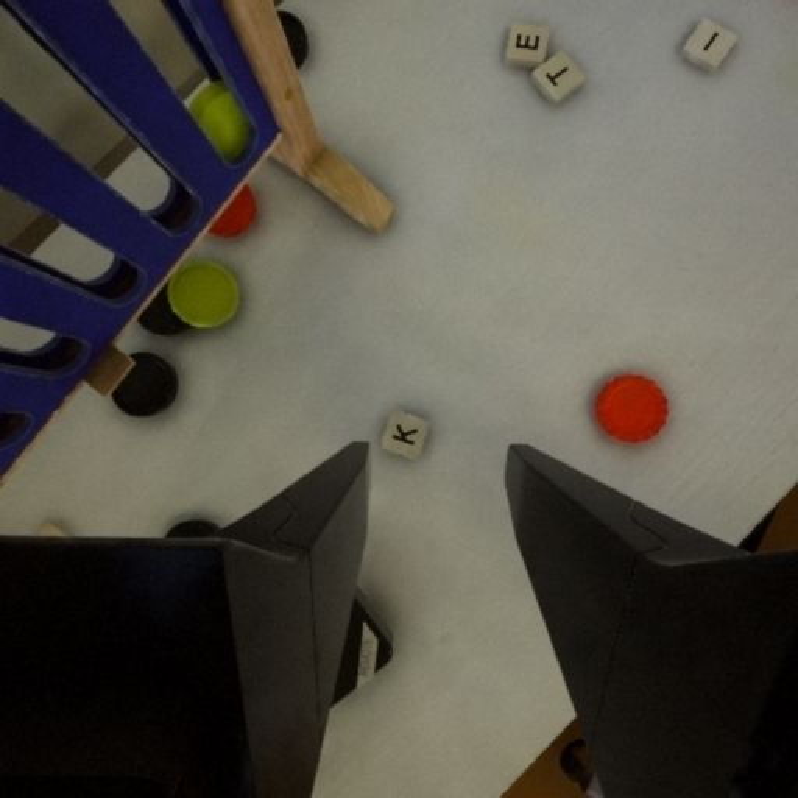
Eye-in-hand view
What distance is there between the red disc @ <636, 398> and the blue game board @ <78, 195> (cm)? about 23 cm
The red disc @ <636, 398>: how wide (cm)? about 3 cm
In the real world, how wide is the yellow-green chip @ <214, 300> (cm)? about 3 cm
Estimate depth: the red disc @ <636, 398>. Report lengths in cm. about 23 cm
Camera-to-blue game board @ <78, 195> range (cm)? about 14 cm
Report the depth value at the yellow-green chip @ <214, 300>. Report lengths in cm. about 24 cm
